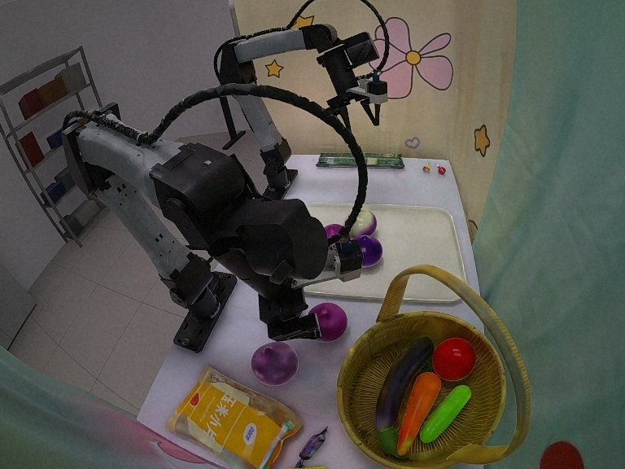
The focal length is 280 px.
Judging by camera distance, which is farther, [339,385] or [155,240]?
[155,240]

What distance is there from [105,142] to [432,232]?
0.673 metres

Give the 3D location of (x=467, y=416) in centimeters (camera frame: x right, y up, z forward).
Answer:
(24.7, -29.0, 32.8)

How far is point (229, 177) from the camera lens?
256 millimetres

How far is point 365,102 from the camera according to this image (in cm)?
62.5

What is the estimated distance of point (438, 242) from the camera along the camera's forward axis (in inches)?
24.23

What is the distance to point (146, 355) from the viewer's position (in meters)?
1.253

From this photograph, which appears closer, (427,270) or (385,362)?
(427,270)

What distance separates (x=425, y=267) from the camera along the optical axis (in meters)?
0.251

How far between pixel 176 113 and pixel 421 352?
45.0cm

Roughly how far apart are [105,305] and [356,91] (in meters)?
2.026

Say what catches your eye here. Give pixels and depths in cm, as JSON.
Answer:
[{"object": "orange toy carrot", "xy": [422, 405], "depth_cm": 32.6}, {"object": "purple wrapped candy", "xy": [314, 440], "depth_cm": 34.2}, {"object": "green food package", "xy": [395, 163], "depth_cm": 87.2}, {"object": "dark purple eggplant", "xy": [416, 351], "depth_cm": 39.0}, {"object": "green toy cucumber", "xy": [452, 407], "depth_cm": 32.0}, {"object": "yellow food bag", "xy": [244, 442], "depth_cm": 32.3}]

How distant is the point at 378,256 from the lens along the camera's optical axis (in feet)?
1.839

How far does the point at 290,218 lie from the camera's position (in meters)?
0.225

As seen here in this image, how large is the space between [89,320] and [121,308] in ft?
1.062

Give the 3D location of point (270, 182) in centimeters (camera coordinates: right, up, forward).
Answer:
(-12.7, 15.7, 82.8)

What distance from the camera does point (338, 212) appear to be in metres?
0.744

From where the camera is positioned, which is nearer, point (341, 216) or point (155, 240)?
point (155, 240)
